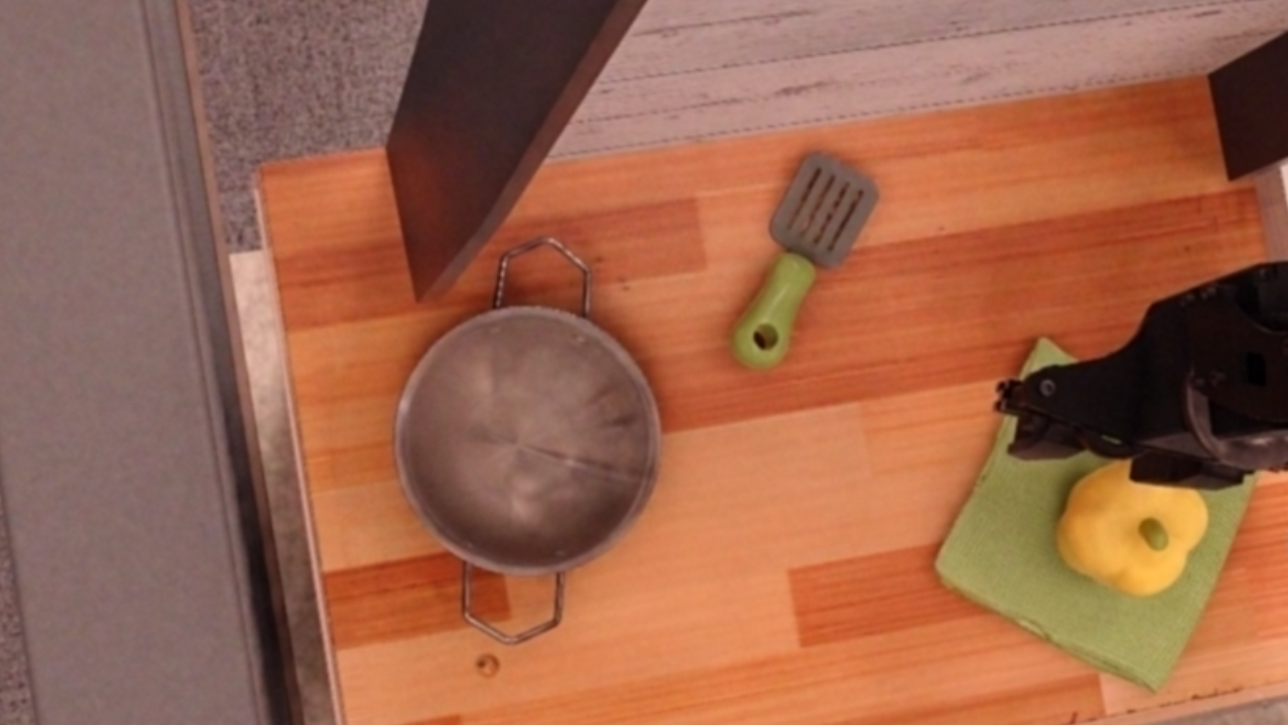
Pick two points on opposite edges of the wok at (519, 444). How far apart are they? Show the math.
Real size ≈ 9.9 cm
Opposite edges: (407, 498), (647, 383)
Apparent size = √((647 - 407)² + (498 - 383)²) = 266 px
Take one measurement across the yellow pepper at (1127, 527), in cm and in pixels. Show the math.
Real size ≈ 4.7 cm
Opposite edges: (1068, 500), (1187, 554)
Apparent size = √((1187 - 1068)² + (554 - 500)²) = 131 px
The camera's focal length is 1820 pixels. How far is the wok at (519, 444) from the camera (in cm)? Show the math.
Depth = focal length · real size / apparent size = 1820 · 9.9 / 266 = 67.7 cm
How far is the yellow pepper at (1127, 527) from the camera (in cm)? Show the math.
Depth = focal length · real size / apparent size = 1820 · 4.7 / 131 = 65.3 cm
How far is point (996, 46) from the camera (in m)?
0.63
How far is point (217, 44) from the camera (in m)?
1.23
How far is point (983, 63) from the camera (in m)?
0.66
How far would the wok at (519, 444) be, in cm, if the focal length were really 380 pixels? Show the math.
Depth = focal length · real size / apparent size = 380 · 9.9 / 266 = 14.1 cm
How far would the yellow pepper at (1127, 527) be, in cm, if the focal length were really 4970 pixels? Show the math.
Depth = focal length · real size / apparent size = 4970 · 4.7 / 131 = 178.3 cm
